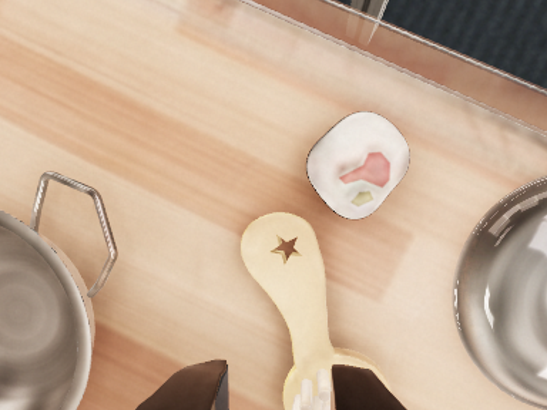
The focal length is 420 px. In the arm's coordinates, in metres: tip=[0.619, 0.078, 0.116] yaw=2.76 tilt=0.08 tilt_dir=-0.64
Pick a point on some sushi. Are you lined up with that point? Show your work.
Sushi: pixel (373, 160)
Spot straight below the gripper: (292, 338)
Error right in the picture ≈ 0.027 m
Error up in the picture ≈ 0.064 m
Picture right, in the arm's axes = (cos(yaw), sin(yaw)) = (cos(2.76), sin(2.76)) = (-0.928, 0.372)
Picture up, in the arm's axes = (-sin(yaw), cos(yaw)) = (-0.372, -0.928)
Move = error right · picture right + error up · picture up = 0.027 · (-0.928, 0.372) + 0.064 · (-0.372, -0.928) = (-0.049, -0.049) m
Goal = tip + move = (0.619, 0.078) + (-0.049, -0.049) = (0.570, 0.029) m
Distance to move = √((-0.049)² + (-0.049)²) = 0.069 m
Lined up (within 0.02 m)? 0.069 ≥ 0.02, so no
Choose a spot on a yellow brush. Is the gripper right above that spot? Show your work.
Yellow brush: pixel (304, 292)
Spot straight below the gripper: (292, 338)
Error right in the picture ≈ 0.004 m
Error up in the picture ≈ 0.017 m
Picture right, in the arm's axes = (cos(yaw), sin(yaw)) = (cos(2.76), sin(2.76)) = (-0.928, 0.372)
Picture up, in the arm's axes = (-sin(yaw), cos(yaw)) = (-0.372, -0.928)
Move = error right · picture right + error up · picture up = 0.004 · (-0.928, 0.372) + 0.017 · (-0.372, -0.928) = (-0.010, -0.014) m
Goal = tip + move = (0.619, 0.078) + (-0.010, -0.014) = (0.609, 0.064) m
Distance to move = √((-0.010)² + (-0.014)²) = 0.017 m
Lined up (within 0.02 m)? 0.017 < 0.02, so yes
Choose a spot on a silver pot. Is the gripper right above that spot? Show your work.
Silver pot: pixel (14, 348)
Spot straight below the gripper: (292, 338)
Error right in the picture ≈ -0.115 m
Error up in the picture ≈ -0.011 m
Picture right, in the arm's axes = (cos(yaw), sin(yaw)) = (cos(2.76), sin(2.76)) = (-0.928, 0.372)
Picture up, in the arm's axes = (-sin(yaw), cos(yaw)) = (-0.372, -0.928)
Move = error right · picture right + error up · picture up = -0.115 · (-0.928, 0.372) + (-0.011) · (-0.372, -0.928) = (0.111, -0.033) m
Goal = tip + move = (0.619, 0.078) + (0.111, -0.033) = (0.730, 0.045) m
Distance to move = √(0.111² + (-0.033)²) = 0.116 m
Lined up (within 0.02 m)? 0.116 ≥ 0.02, so no
